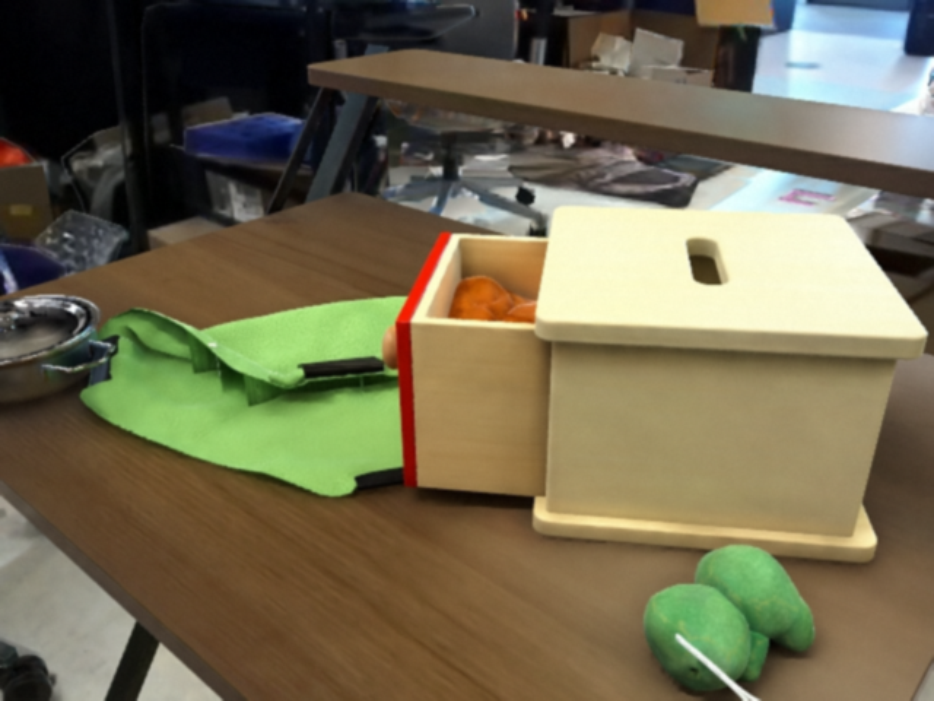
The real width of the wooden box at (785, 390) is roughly 8.3 inches.
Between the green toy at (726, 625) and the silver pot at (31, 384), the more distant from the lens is the silver pot.
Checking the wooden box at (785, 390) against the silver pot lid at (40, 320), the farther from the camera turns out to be the silver pot lid.
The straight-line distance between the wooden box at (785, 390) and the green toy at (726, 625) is 3.9 inches.
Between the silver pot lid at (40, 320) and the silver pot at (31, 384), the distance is 2.0 inches.
